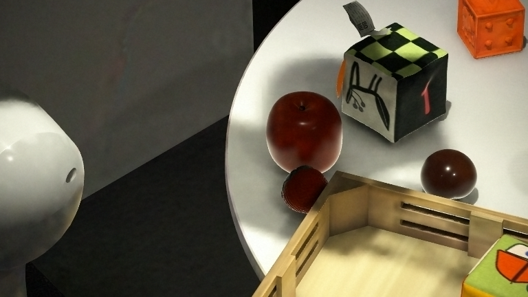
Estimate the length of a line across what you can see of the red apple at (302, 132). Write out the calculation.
True size ~ 7.3 cm
Edge pixels: (266, 132), (342, 132)
Size in the image = 342 - 266 = 76 px
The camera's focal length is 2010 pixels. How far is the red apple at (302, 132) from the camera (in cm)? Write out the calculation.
Distance = focal length * true size / size in the image = 2010 * 7.3 / 76 = 193.1 cm
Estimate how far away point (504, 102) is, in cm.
204.5
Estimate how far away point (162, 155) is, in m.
3.18
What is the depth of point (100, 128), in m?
3.05
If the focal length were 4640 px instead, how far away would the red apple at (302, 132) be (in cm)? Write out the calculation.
Distance = focal length * true size / size in the image = 4640 * 7.3 / 76 = 445.7 cm
